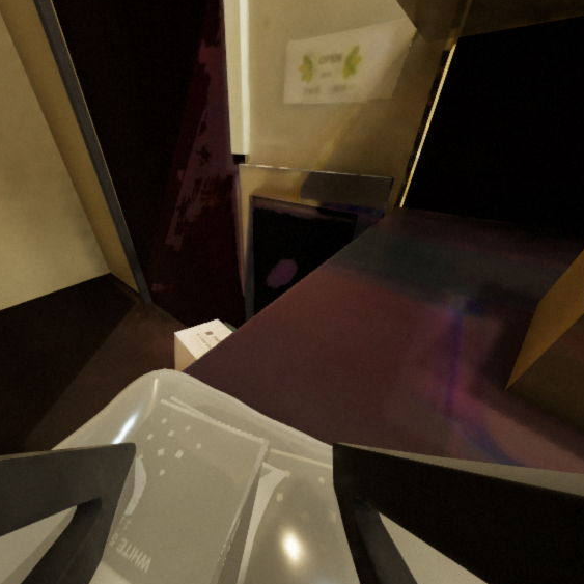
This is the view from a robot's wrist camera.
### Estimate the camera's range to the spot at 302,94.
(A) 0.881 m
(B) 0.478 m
B

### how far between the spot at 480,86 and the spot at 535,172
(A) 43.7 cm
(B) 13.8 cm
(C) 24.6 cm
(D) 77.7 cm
B

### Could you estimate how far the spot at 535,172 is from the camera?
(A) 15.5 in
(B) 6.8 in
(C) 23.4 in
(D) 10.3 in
A

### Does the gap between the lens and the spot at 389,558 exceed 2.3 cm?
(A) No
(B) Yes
B

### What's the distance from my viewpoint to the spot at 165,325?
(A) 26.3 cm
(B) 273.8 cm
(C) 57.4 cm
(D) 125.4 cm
D

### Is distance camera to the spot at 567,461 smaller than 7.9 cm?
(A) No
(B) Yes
A

